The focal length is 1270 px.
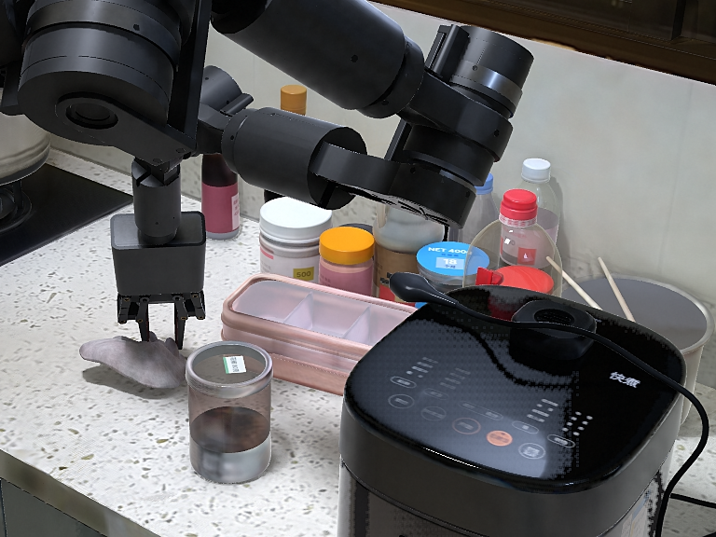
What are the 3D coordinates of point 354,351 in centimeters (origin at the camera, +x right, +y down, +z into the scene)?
(-0.4, 9.2, 139.8)

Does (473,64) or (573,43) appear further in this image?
(573,43)

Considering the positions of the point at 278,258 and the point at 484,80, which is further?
the point at 278,258

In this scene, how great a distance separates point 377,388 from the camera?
1.05 meters

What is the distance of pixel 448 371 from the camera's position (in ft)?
3.54

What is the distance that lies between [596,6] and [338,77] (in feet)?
2.01

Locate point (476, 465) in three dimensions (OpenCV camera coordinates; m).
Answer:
(0.091, 0.150, 0.966)

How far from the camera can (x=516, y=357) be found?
1.10 metres

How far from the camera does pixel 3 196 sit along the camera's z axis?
1.84 metres

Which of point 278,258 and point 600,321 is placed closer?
point 600,321

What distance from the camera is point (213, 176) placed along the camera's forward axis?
1.72 m

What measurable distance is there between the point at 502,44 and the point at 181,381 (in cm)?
64.2

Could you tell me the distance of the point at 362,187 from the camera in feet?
3.30

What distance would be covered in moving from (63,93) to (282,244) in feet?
2.87

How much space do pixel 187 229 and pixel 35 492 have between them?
31.6cm

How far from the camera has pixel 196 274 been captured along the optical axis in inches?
52.85

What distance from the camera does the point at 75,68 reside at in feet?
2.23
